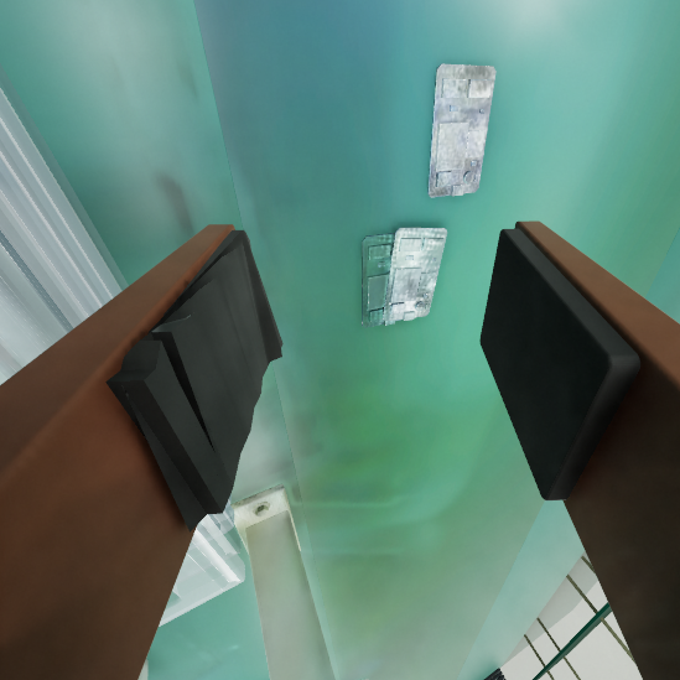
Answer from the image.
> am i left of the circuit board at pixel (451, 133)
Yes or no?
Yes.
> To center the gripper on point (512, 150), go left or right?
Right.
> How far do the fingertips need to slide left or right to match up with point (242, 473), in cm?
Left: 9.8 cm.
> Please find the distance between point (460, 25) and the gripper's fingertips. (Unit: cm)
16.5 cm.
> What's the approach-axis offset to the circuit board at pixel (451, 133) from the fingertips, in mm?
147 mm.
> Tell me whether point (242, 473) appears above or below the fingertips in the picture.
Below.
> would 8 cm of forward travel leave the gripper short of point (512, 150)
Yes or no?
Yes.
